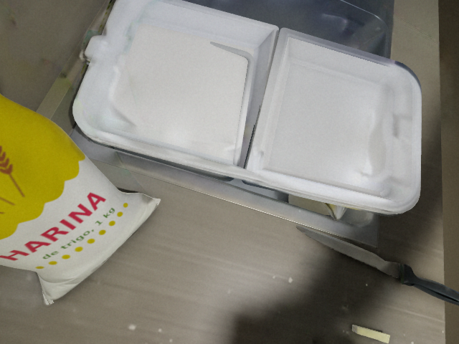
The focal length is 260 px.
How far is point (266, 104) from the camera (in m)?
0.359
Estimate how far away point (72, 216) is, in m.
0.220
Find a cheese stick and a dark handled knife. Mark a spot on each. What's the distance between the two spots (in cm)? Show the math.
Cheese stick: at (359, 330), depth ≈ 33.3 cm
Dark handled knife: at (451, 294), depth ≈ 37.2 cm
Gap in the image plane ≈ 15.3 cm
Depth gap = 37.2 − 33.3 = 3.9 cm
Total distance = √(gap in the image plane² + depth gap²) = √(15.3² + 3.9²) = 15.8 cm
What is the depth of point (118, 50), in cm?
34.4
